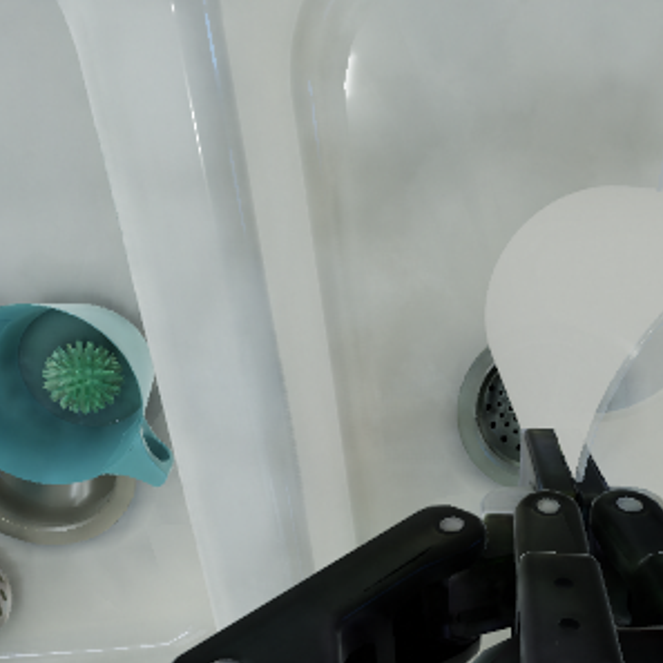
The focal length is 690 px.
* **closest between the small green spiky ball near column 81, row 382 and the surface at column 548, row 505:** The surface at column 548, row 505
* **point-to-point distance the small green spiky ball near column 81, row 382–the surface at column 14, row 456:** 5 cm
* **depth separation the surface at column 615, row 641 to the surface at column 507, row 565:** 4 cm
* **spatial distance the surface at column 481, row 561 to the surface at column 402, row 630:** 2 cm
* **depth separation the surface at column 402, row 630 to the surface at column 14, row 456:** 28 cm
